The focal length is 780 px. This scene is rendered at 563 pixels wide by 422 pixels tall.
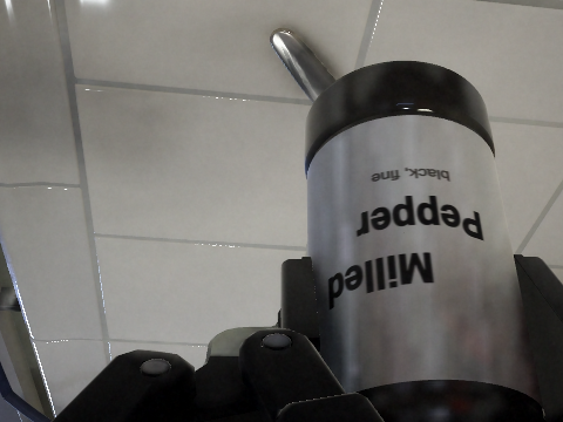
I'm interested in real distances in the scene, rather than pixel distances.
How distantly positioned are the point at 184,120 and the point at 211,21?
0.176 feet

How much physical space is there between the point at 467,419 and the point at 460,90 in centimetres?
7.8

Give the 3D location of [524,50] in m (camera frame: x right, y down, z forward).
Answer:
(0.091, -0.060, 0.289)

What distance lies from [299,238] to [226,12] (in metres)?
0.145

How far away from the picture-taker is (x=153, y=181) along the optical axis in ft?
1.160

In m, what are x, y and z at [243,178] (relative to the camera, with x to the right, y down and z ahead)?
(-0.017, -0.015, 0.352)

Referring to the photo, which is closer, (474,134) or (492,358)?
(492,358)

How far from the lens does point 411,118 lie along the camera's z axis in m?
0.164

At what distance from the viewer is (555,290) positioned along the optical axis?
0.482 feet

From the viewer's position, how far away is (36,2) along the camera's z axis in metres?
0.274

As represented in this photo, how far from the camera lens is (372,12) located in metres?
0.276

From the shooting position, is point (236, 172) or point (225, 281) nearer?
point (236, 172)

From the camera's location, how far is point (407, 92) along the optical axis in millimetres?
168

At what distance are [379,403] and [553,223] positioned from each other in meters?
0.276

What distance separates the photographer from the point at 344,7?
274mm

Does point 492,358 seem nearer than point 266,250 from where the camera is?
Yes

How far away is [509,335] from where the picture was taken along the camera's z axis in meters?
0.140

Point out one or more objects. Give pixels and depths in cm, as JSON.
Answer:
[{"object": "utensil", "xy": [311, 66], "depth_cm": 29.0}]
